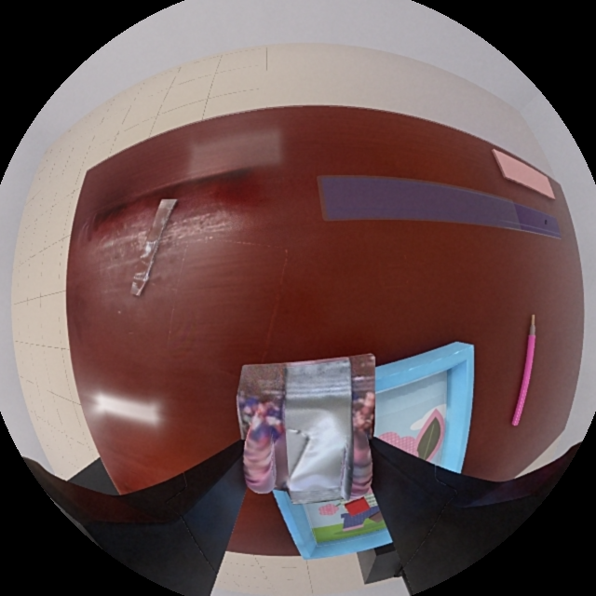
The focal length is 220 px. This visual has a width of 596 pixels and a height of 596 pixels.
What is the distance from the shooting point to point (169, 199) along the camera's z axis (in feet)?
0.40

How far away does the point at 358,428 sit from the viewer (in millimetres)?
70

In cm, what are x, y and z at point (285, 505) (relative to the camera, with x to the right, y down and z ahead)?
(-0.8, 13.4, 9.7)

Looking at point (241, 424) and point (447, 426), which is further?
point (447, 426)

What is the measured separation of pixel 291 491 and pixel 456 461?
0.13 meters

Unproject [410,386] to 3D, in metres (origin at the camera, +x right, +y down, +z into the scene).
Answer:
(0.069, 0.054, 0.116)

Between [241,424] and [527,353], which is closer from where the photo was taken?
[241,424]

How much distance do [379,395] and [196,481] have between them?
0.11 meters

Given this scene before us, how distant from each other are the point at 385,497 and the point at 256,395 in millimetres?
59

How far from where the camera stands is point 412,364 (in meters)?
0.11

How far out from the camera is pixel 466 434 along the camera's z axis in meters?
0.10

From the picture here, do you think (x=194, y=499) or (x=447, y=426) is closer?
(x=194, y=499)

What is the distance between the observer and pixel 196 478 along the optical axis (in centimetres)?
4.0

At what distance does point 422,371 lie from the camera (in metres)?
0.10

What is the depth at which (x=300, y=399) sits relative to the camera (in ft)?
0.23

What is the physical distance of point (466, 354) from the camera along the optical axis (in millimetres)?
101

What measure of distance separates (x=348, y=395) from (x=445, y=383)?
0.311 ft
